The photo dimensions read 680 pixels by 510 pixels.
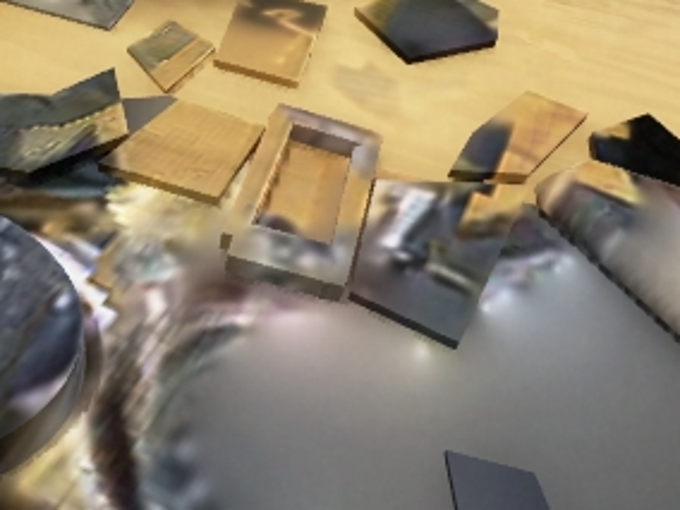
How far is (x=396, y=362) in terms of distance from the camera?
111mm

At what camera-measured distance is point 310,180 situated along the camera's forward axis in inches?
5.13

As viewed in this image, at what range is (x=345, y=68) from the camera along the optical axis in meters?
0.15

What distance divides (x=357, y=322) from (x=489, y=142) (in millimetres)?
49

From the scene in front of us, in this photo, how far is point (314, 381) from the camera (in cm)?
10.6

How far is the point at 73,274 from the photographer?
0.11m

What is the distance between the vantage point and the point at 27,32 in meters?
0.14

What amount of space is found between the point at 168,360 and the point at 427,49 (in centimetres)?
9.1

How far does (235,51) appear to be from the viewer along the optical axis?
0.15m

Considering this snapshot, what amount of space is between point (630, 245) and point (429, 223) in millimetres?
29

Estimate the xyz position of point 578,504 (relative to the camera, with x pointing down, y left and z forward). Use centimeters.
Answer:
(2.9, -2.7, 10.5)

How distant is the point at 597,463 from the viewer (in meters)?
0.11

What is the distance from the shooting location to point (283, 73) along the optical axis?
0.15m

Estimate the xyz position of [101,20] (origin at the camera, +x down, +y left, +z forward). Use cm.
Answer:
(-5.0, 5.0, 14.7)

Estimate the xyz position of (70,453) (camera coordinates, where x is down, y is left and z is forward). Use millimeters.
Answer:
(25, 34, 91)
